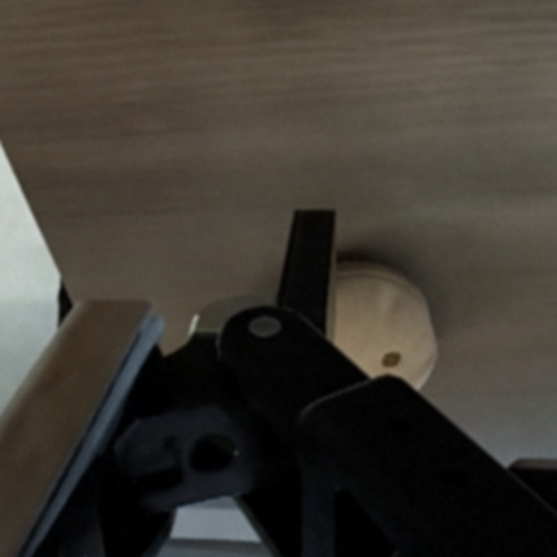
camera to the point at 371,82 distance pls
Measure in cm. 21.1 centimeters
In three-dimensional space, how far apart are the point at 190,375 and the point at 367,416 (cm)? 3.2 centimeters
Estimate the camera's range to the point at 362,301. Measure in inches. 9.4 inches
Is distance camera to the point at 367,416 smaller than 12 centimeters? Yes
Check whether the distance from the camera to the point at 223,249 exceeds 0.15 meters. Yes
